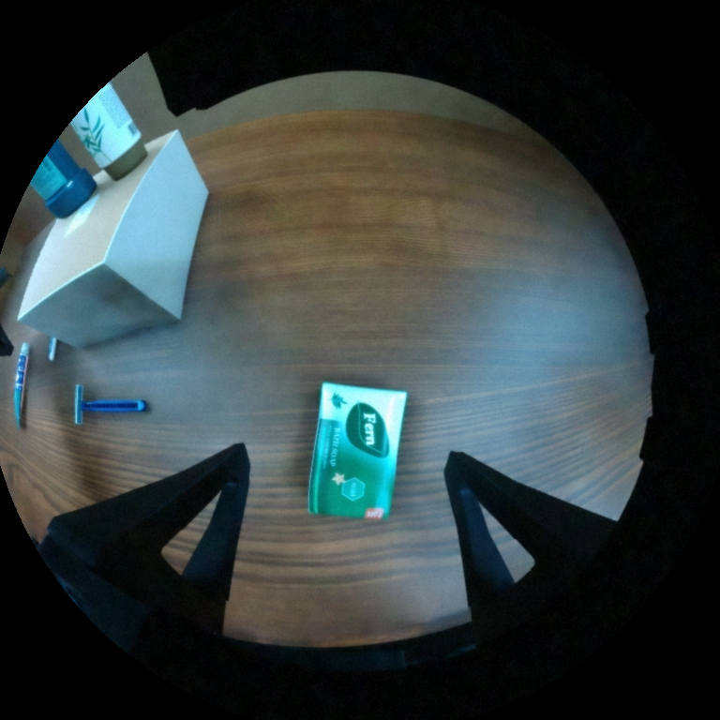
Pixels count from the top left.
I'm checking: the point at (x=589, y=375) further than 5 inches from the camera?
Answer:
yes
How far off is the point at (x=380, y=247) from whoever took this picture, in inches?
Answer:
about 8.8 inches
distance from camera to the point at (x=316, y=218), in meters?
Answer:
about 0.230 meters
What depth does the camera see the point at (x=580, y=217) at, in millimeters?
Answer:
about 278 millimeters
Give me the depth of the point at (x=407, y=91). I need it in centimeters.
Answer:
about 27.4 centimeters
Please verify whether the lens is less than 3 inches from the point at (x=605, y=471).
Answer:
no
